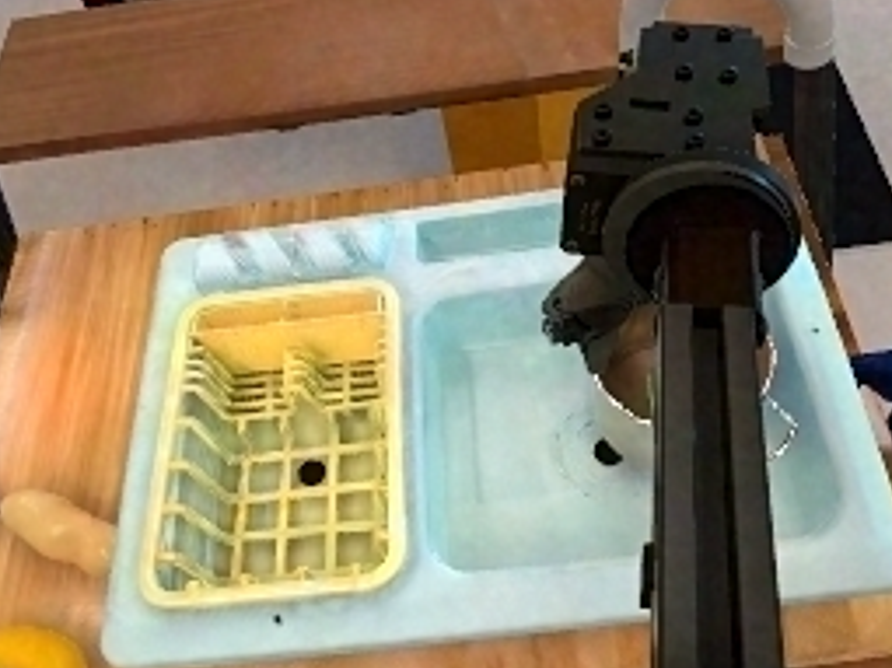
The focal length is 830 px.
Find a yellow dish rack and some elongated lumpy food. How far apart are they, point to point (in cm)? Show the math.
Yellow dish rack: pixel (253, 323), depth: about 49.9 cm
Elongated lumpy food: pixel (33, 522), depth: about 49.8 cm
Gap in the image plane: about 17.7 cm
Depth gap = 49.9 - 49.8 = 0.1 cm
Distance = sqrt(gap in the image plane^2 + depth gap^2) = sqrt(17.7^2 + 0.1^2) = 17.7 cm
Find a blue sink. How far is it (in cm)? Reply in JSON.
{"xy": [501, 508], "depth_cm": 47.4}
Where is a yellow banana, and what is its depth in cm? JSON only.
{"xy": [26, 652], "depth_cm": 45.8}
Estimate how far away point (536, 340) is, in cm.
52.7
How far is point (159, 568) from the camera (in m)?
0.41
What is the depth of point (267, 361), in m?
0.50
